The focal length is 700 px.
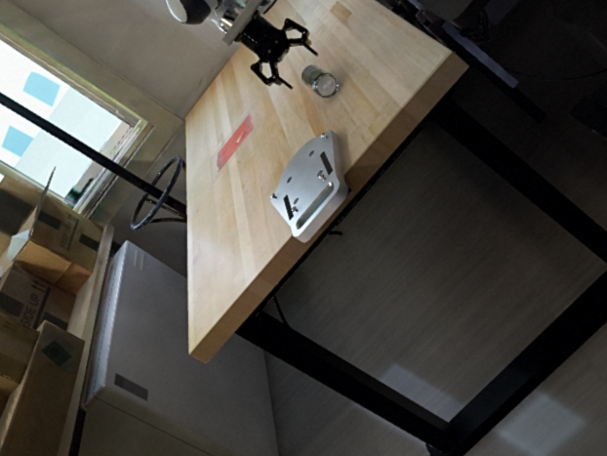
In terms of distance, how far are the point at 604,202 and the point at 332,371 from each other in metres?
0.818

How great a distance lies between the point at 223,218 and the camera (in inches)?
65.18

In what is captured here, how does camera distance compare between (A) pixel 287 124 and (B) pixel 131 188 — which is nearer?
(A) pixel 287 124

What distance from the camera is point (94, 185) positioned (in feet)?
9.246

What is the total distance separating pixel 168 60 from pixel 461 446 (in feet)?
5.616

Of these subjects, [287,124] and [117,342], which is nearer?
[287,124]

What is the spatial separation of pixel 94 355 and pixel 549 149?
4.970ft

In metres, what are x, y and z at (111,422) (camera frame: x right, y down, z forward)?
(-0.559, 0.566, 2.042)

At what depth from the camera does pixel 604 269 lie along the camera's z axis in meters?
1.649

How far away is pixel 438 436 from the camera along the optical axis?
1.656 meters

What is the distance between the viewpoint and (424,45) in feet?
4.169

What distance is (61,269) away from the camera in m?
2.513

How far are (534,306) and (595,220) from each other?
10.27 inches

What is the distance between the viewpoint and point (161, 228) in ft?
9.572

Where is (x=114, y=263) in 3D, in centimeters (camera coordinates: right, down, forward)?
(-72.1, 13.4, 266.5)

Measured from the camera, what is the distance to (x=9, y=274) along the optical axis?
2.395 metres

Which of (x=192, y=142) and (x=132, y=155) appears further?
(x=132, y=155)
